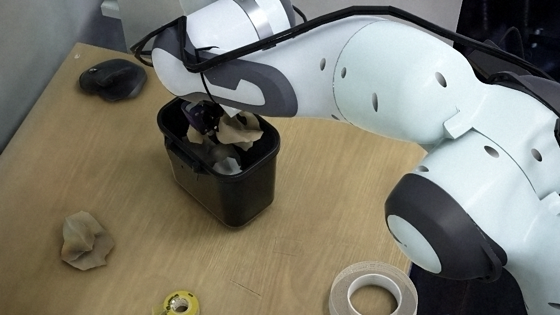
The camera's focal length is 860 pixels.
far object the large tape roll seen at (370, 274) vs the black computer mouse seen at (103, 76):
The black computer mouse.
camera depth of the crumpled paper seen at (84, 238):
1.34 meters.
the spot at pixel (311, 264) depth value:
1.37 meters.
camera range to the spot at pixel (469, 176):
0.74 meters.
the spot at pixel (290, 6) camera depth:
1.04 meters.
